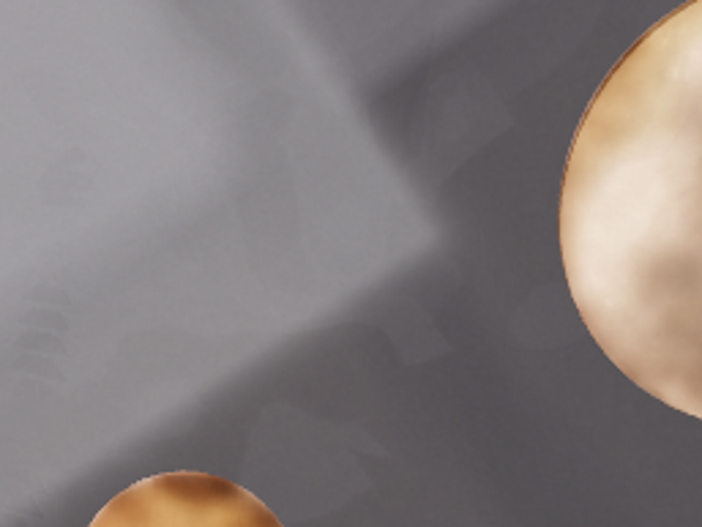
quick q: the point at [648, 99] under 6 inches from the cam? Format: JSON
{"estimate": false}
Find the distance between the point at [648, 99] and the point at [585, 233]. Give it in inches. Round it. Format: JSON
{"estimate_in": 1}
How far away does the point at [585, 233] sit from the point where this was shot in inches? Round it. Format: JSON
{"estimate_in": 12}
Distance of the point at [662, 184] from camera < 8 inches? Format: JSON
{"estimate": false}
